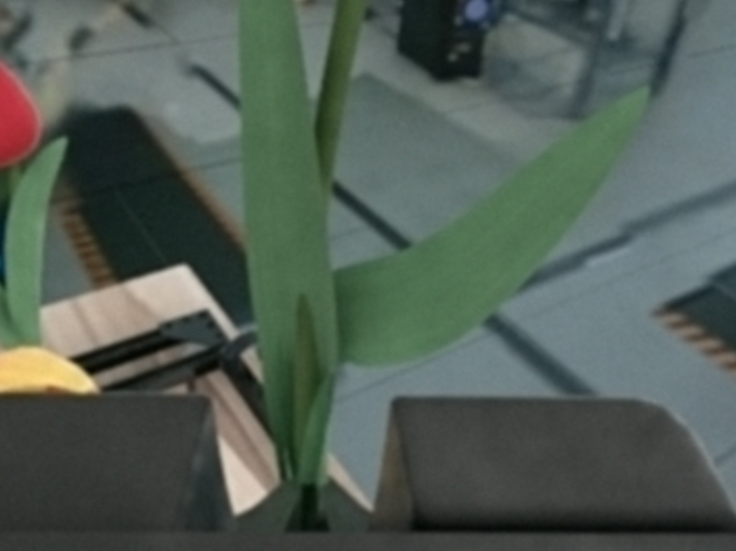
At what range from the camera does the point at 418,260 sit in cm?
13.8

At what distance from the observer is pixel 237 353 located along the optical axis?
0.76 meters

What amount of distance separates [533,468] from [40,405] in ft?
0.10

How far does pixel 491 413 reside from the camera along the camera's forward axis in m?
0.05

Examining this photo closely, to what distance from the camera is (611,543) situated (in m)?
0.04

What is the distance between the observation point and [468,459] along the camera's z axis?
0.05 meters

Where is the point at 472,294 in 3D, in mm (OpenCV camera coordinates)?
(18, 3, 134)

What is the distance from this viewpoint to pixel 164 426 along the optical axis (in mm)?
47

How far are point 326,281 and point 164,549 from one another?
9.1 cm

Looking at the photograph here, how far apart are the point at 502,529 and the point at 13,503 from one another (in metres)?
0.03

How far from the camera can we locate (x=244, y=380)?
768 mm

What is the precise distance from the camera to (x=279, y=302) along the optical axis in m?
0.14

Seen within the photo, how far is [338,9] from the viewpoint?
0.11 metres

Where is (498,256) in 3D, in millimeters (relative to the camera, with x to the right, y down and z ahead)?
(23, -4, 132)

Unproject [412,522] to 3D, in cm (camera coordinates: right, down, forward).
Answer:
(0.2, 1.4, 4.4)
